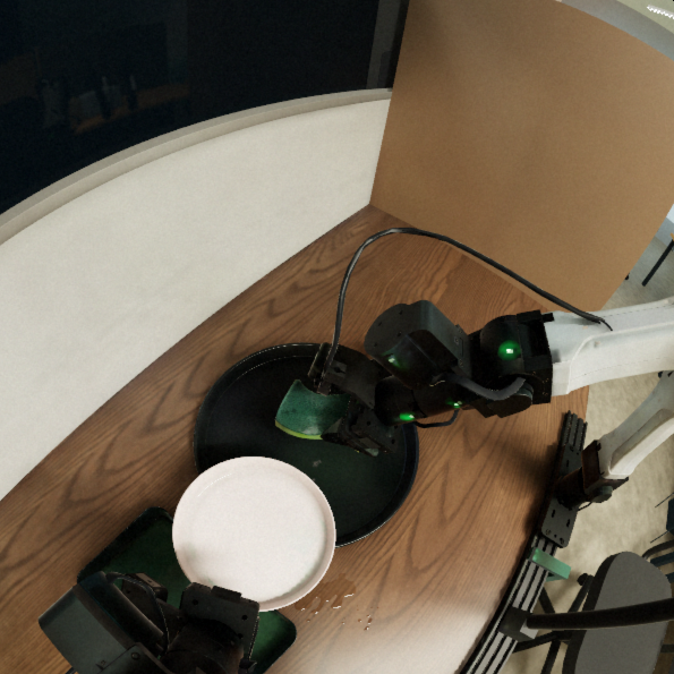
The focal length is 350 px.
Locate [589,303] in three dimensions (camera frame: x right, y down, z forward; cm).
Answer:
(68.6, -9.7, 78.3)

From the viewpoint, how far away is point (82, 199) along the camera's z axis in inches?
12.56

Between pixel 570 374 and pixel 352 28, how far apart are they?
0.785 m

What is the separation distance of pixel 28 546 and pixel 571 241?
1.283 meters

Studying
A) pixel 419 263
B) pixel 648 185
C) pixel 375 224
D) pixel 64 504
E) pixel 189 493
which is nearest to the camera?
pixel 189 493

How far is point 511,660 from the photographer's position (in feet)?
2.659

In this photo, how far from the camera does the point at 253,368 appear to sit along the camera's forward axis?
0.616 m

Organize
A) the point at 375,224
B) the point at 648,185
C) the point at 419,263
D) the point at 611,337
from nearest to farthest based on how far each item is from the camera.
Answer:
the point at 611,337 → the point at 648,185 → the point at 419,263 → the point at 375,224

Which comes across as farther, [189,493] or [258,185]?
[258,185]

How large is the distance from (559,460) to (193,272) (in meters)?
0.770

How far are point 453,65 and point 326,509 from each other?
952 millimetres

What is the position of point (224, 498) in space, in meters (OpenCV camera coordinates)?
(-0.131, 0.193, 0.372)

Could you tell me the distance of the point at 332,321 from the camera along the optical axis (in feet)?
2.371

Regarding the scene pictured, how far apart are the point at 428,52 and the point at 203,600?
42.51 inches

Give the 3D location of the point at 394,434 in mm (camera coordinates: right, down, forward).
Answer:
(68, 112, 393)

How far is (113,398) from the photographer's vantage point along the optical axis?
1.738ft

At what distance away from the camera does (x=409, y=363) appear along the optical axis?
0.966 feet

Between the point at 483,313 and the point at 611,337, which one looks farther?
the point at 483,313

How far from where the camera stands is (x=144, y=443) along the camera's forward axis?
0.492 meters

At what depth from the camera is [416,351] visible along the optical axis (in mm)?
291

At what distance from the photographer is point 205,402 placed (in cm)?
53.3

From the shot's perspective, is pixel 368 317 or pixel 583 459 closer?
pixel 583 459

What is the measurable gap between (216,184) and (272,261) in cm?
28.6
